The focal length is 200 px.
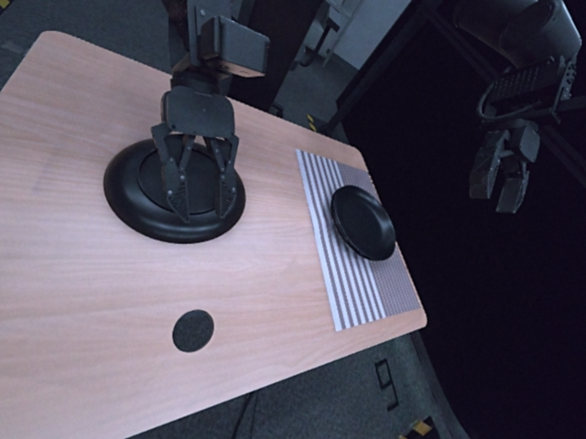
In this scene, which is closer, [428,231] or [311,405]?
[311,405]

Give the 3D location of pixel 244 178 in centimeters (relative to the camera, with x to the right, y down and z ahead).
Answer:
(-10.0, -8.5, 42.1)

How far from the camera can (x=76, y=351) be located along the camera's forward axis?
0.208 m

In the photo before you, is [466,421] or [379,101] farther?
[379,101]

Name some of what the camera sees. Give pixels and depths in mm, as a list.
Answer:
- black plate [363,209]: 554 mm

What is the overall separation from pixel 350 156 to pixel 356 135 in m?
1.132

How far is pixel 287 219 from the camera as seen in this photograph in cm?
43.1

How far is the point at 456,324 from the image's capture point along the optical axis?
0.979 meters

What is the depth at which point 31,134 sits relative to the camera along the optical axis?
269 mm

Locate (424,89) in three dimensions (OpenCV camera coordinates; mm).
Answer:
(811, -805, 1245)

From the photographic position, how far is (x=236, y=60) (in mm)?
156

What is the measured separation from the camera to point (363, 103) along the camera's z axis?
64.74 inches

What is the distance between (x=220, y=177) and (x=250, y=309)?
0.670 feet

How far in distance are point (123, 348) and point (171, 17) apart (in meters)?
0.387

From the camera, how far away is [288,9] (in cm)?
48.5

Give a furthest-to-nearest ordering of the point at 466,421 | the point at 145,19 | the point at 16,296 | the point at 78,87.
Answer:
the point at 145,19, the point at 466,421, the point at 78,87, the point at 16,296

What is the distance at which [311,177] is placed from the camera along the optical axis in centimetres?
53.5

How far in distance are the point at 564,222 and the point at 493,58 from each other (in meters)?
0.855
